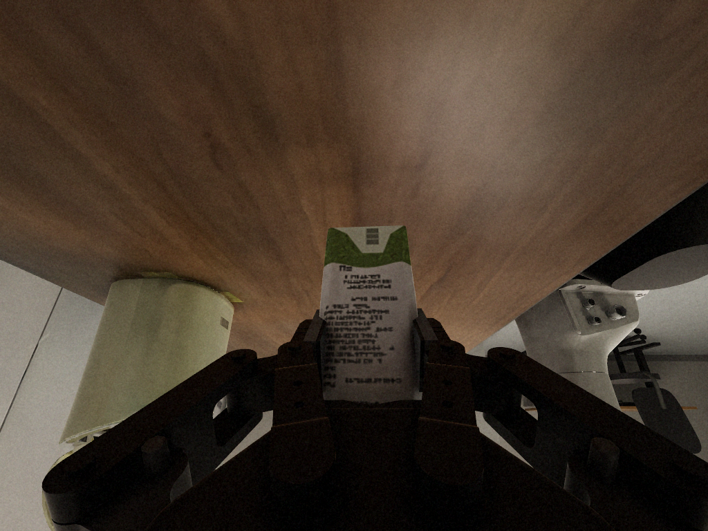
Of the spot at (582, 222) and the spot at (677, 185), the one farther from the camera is the spot at (582, 222).
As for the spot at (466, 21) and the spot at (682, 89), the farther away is the spot at (682, 89).
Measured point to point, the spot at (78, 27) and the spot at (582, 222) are 324 mm apart.
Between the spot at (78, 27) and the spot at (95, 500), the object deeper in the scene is the spot at (78, 27).
